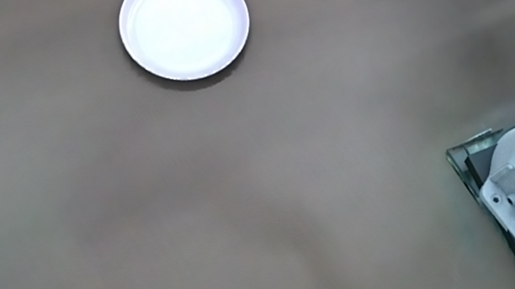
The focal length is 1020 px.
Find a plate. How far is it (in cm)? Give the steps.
Pixel: (166, 30)
Opposite edges: (119, 22), (248, 22)
Span in pixels = 248 − 119 = 129 px
Actual span ≈ 18.5 cm
Distance from the camera = focal length × actual span ÷ span in pixels = 1020 × 18.5 ÷ 129 = 146.3 cm
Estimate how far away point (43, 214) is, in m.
1.355
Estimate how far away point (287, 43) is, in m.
1.477
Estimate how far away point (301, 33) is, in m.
1.485
